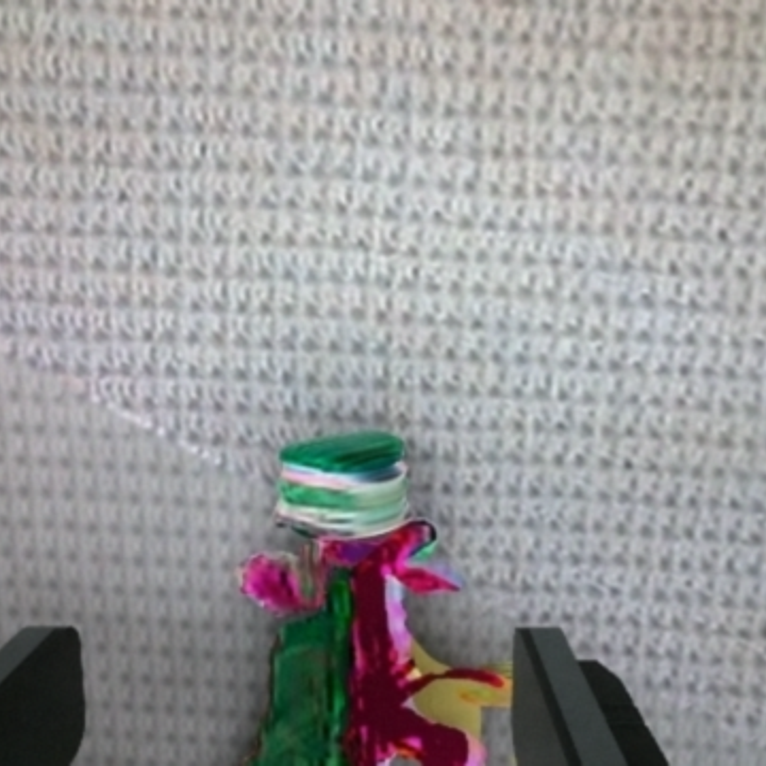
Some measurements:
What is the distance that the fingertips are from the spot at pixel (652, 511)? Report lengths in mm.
166 millimeters
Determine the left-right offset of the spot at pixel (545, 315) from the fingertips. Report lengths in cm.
6.6 centimeters to the right
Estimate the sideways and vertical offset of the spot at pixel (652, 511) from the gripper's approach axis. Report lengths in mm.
106 millimeters to the right and 16 millimeters down
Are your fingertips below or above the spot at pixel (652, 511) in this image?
below
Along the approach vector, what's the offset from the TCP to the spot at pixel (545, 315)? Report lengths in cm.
12.6 centimeters
